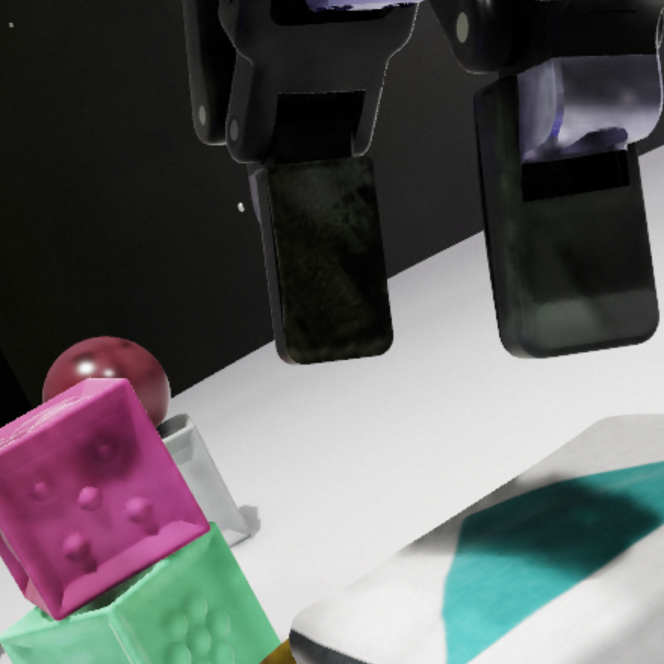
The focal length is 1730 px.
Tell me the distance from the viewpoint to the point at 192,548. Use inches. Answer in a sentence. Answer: I'd say 20.7 inches.
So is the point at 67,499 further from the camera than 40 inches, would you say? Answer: nope
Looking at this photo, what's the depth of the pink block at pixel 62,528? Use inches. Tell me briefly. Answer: Approximately 20.0 inches.
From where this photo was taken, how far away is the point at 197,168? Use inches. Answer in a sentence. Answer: I'd estimate 64.9 inches.
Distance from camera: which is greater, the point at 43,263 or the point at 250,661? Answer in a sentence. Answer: The more distant is the point at 43,263.
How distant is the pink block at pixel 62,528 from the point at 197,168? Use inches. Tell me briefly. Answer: Somewhere around 45.6 inches.
